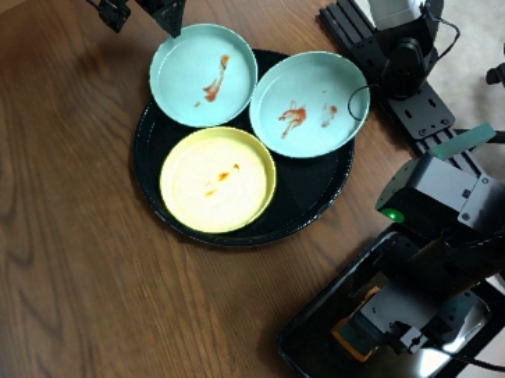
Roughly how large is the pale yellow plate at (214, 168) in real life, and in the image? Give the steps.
True size: about 18.5 cm
Edge pixels: (161, 179), (275, 179)
Size in the image = 275 - 161 = 114 px
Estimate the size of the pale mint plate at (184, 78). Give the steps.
True size: about 18.3 cm
Edge pixels: (165, 113), (241, 37)
Size in the image = sqrt((241 - 165)^2 + (113 - 37)^2) = 107 px
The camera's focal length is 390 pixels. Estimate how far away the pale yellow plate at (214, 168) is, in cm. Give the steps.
Depth = focal length * true size / size in the image = 390 * 18.5 / 114 = 63.3 cm
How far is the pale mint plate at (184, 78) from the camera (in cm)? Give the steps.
Depth = focal length * true size / size in the image = 390 * 18.3 / 107 = 66.7 cm
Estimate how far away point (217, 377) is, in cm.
56.4
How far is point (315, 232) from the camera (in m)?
0.601
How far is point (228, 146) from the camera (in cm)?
65.6
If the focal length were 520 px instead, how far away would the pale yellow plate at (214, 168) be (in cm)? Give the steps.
Depth = focal length * true size / size in the image = 520 * 18.5 / 114 = 84.4 cm
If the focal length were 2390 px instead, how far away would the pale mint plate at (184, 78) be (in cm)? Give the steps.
Depth = focal length * true size / size in the image = 2390 * 18.3 / 107 = 408.8 cm
